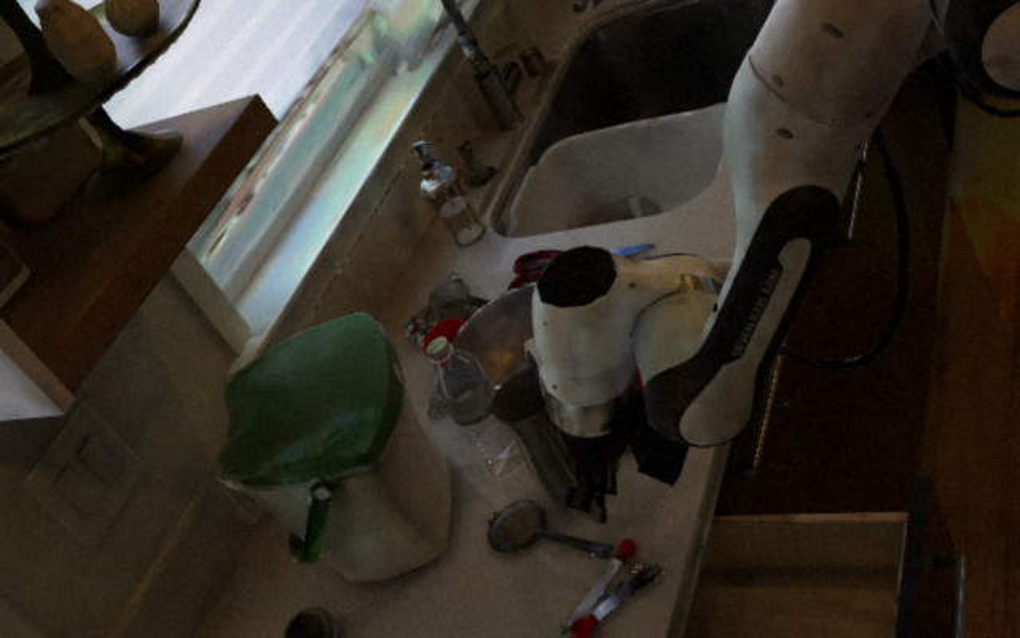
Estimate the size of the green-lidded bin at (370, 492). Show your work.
True span ≈ 30.8 cm
Edges: (275, 346), (382, 581)
Span in pixels = √((382 - 275)² + (581 - 346)²) = 258 px
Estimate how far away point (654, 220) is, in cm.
167.8
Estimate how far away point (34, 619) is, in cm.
127.9
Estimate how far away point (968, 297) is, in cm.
258.4
